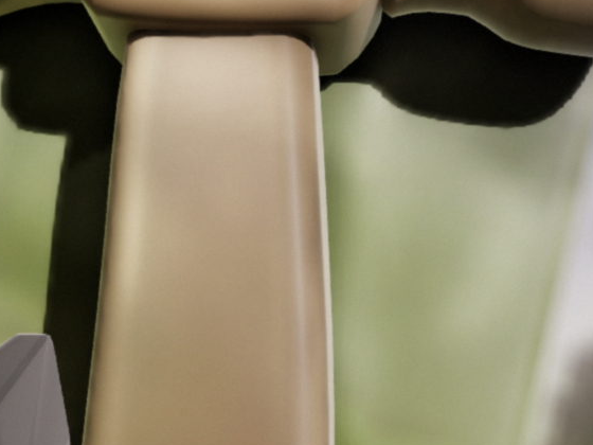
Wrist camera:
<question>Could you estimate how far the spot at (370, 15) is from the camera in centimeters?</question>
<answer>Approx. 16.7cm</answer>
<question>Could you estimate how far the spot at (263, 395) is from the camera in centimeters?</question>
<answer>Approx. 15.1cm</answer>
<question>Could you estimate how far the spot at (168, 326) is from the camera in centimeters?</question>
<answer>Approx. 15.4cm</answer>
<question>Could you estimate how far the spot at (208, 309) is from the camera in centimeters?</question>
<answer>Approx. 15.4cm</answer>
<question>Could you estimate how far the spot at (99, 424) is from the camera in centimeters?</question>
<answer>Approx. 15.3cm</answer>
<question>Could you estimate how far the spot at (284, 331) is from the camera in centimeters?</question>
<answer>Approx. 15.2cm</answer>
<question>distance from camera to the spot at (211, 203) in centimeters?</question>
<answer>Approx. 15.6cm</answer>
